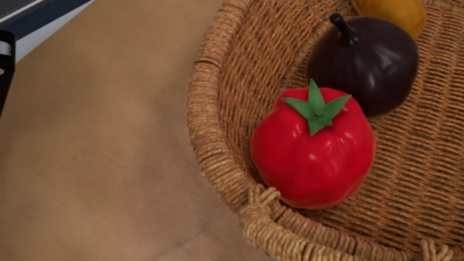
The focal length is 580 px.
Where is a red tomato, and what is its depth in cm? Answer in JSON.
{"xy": [323, 142], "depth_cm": 35.2}
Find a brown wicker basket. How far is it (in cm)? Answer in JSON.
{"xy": [228, 168], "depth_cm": 31.9}
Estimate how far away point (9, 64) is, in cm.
31.6
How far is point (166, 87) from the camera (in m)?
0.486
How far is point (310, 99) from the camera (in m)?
0.370
